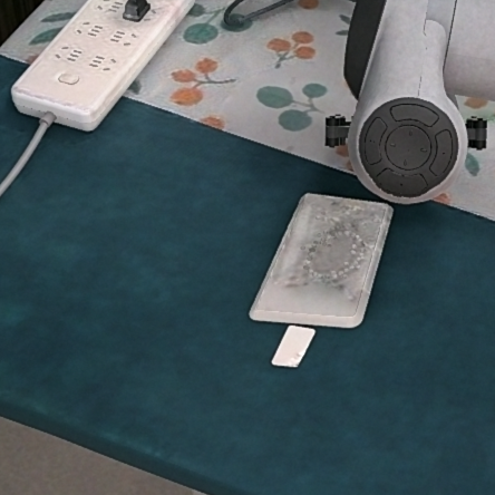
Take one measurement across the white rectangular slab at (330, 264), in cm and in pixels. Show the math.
Real span ≈ 8.9 cm
Opposite edges: (277, 249), (374, 277)
Span in the image = √((374 − 277)² + (277 − 249)²) = 101 px
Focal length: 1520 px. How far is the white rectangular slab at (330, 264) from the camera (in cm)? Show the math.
Depth = focal length × real span ÷ span in the image = 1520 × 8.9 ÷ 101 = 133.9 cm
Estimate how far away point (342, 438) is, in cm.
119.2
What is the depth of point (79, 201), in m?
1.391
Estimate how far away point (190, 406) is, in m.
1.219
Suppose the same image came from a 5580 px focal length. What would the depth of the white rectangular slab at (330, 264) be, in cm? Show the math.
Depth = focal length × real span ÷ span in the image = 5580 × 8.9 ÷ 101 = 491.7 cm
